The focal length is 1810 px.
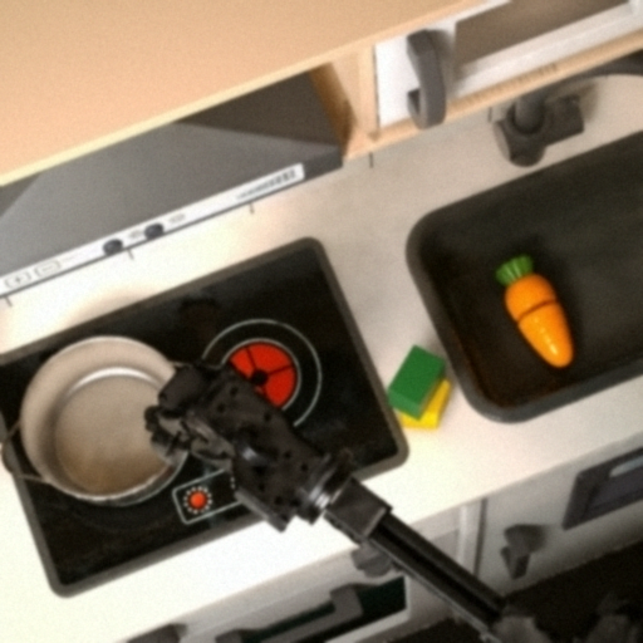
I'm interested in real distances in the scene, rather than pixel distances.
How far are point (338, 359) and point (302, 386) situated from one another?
0.111ft

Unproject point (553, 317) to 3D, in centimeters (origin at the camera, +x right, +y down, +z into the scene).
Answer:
(17.7, -0.3, 138.5)

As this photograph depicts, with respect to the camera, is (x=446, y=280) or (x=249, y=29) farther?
(x=446, y=280)

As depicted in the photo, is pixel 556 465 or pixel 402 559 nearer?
pixel 402 559

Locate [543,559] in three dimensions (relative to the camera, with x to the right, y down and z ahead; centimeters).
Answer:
(20.9, 22.4, 170.5)

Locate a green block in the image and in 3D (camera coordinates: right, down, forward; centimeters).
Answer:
(412, 386), at (6.4, 4.5, 126.2)

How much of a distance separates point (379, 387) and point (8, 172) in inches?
17.42

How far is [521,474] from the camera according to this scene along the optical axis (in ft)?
4.322

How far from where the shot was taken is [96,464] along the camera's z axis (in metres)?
1.332

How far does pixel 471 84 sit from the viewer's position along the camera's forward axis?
43.81 inches

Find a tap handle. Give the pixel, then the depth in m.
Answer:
(569,109), 1.364 m

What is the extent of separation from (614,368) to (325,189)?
10.32 inches

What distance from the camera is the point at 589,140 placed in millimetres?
1403

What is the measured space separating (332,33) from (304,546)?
1.479 feet

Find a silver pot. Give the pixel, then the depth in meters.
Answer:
(82,437), 1.339 meters

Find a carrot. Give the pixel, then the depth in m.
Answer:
[531, 300], 1.387 m

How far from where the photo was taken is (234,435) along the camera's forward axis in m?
1.013

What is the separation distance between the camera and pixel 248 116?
3.568 feet

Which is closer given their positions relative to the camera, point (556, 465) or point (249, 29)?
point (249, 29)

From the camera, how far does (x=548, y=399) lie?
1329 millimetres

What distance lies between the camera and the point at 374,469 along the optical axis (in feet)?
4.332
